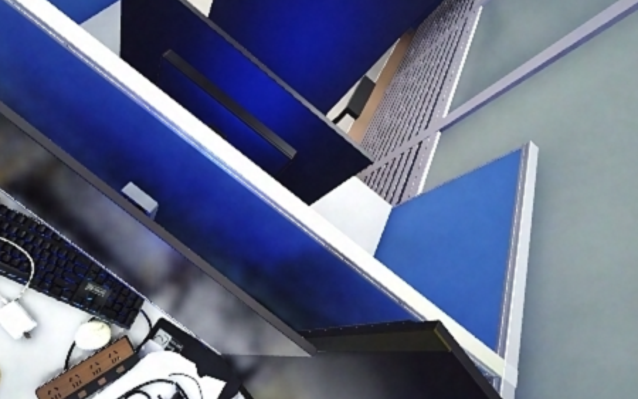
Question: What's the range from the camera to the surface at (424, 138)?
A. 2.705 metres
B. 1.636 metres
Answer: B.

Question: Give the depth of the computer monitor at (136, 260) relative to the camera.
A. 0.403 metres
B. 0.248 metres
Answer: A.

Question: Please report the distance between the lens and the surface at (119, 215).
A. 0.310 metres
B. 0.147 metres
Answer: A.

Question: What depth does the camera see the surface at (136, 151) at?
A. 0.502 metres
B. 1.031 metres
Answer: A.

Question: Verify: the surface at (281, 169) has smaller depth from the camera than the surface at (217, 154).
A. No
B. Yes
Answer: A.

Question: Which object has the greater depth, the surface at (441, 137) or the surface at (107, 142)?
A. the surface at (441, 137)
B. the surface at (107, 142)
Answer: A.

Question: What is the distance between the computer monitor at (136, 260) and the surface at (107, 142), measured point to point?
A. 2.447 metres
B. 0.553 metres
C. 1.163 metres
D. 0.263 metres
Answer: D.

